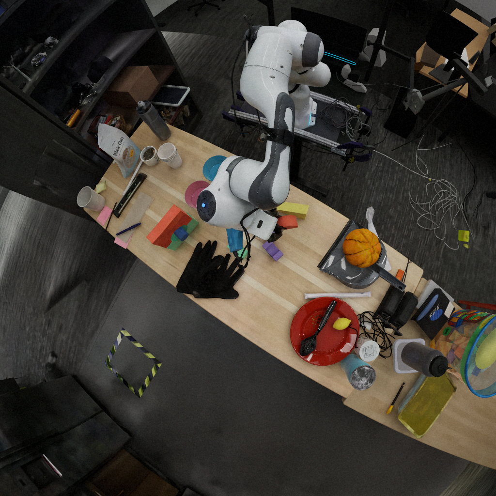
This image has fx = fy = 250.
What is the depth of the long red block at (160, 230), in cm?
84.4
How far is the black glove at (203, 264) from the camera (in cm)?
98.3
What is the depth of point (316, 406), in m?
1.661
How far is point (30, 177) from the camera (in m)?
0.914
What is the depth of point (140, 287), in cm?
202.7
